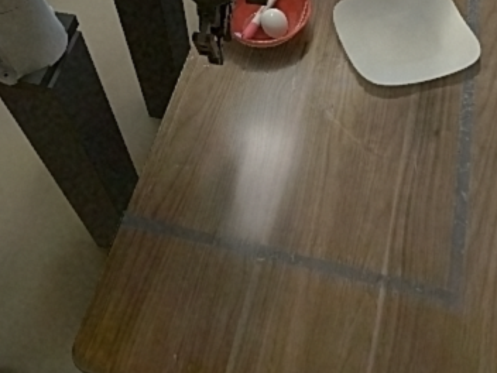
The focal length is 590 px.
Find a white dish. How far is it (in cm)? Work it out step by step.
Position in the image: (390, 44)
Edge pixels: (344, 49), (464, 20)
Size in pixels = √((464 - 344)² + (49 - 20)²) = 123 px
Real size ≈ 21.3 cm
Depth = focal length · real size / size in pixels = 590 · 21.3 / 123 = 102.2 cm
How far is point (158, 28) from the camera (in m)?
1.65
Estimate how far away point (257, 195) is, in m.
0.91
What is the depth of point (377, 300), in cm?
80.6
